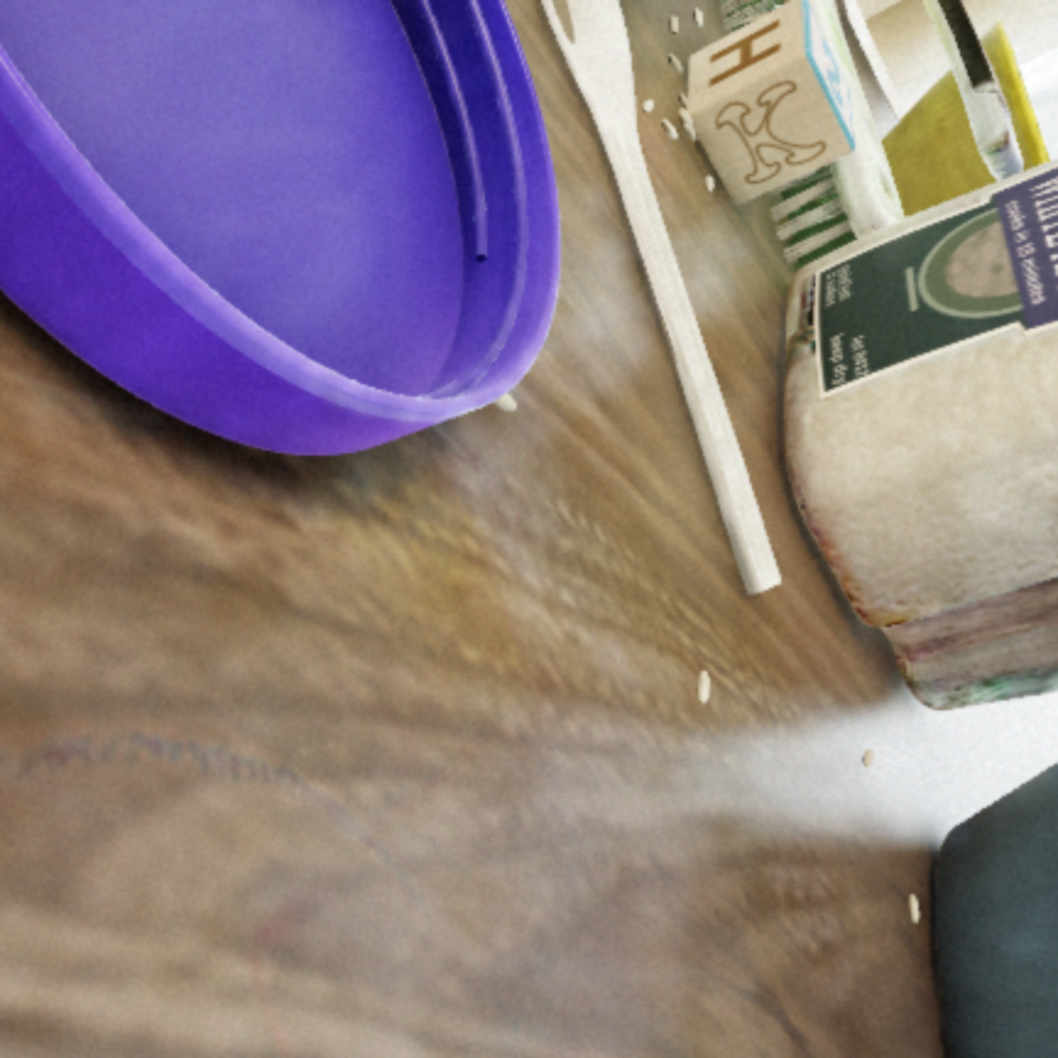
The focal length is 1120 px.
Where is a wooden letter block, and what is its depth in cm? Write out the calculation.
Pixel: (753, 140)
Edge pixels: (734, 32), (804, 173)
Size in the image = √((804 - 734)² + (173 - 32)²) = 157 px
Actual size ≈ 4.1 cm
Distance from the camera = focal length · actual size / size in the image = 1120 · 4.1 / 157 = 29.2 cm
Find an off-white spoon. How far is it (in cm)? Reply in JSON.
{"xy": [593, 45], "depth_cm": 22.9}
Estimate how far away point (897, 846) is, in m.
0.251
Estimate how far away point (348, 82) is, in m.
0.136
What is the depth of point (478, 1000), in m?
0.114
